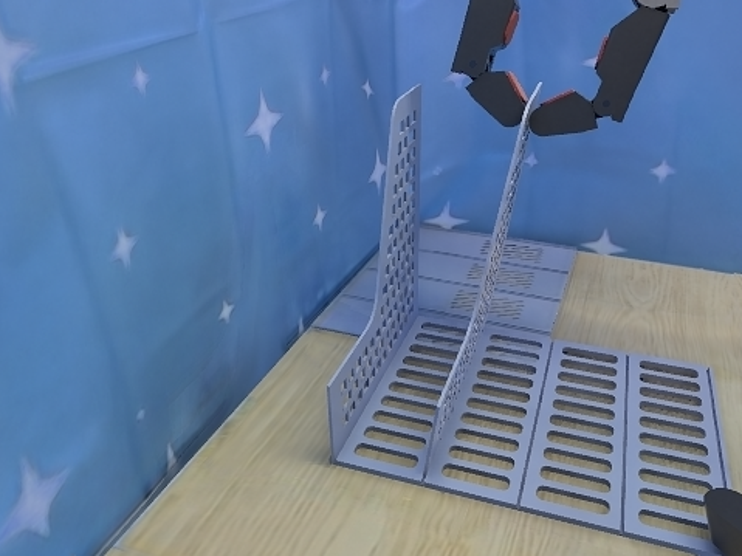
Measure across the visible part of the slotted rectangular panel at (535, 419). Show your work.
Physical size ~ 32.5 cm
Opposite edges: (381, 381), (727, 467)
Apparent size = sqrt((727 - 381)**2 + (467 - 381)**2) = 357 px
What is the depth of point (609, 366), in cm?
69.1
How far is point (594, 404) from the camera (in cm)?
63.6
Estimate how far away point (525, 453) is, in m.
0.578
